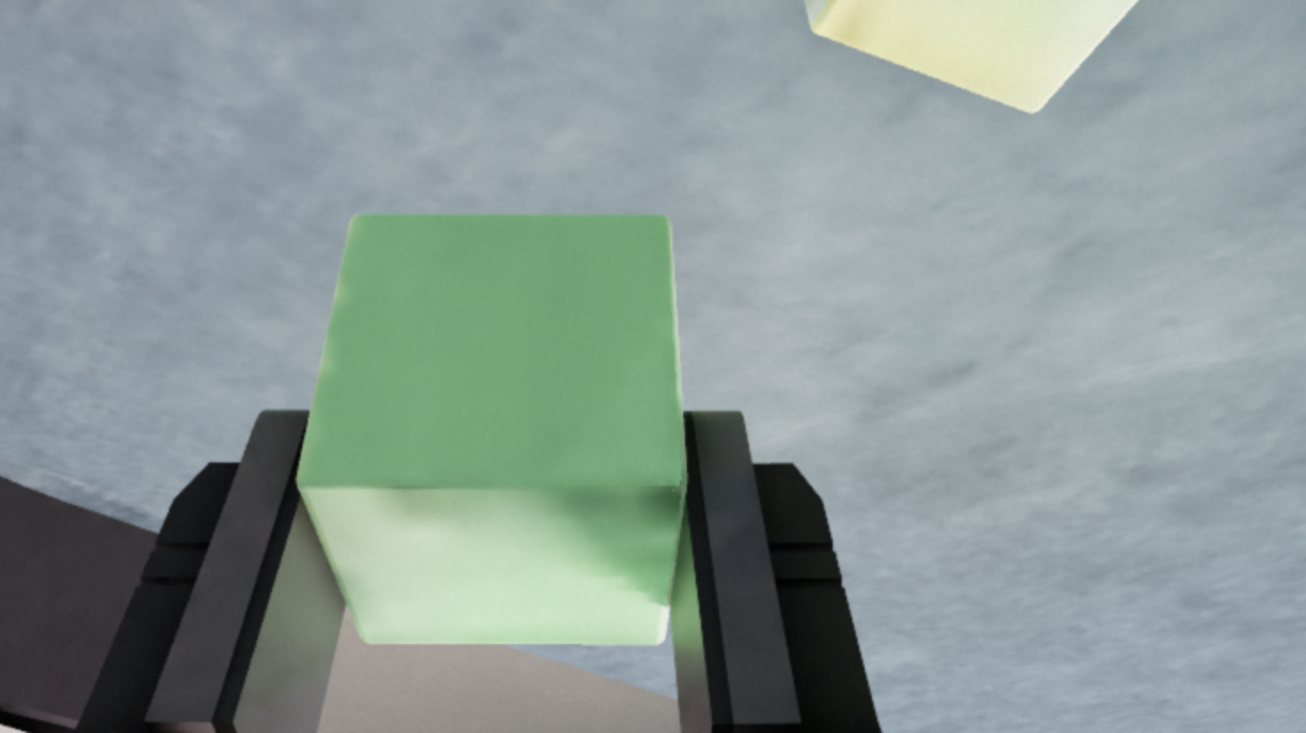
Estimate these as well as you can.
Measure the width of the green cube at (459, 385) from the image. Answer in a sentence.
It's about 3.5 centimetres across.

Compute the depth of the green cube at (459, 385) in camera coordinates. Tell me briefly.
Around 9.8 centimetres.

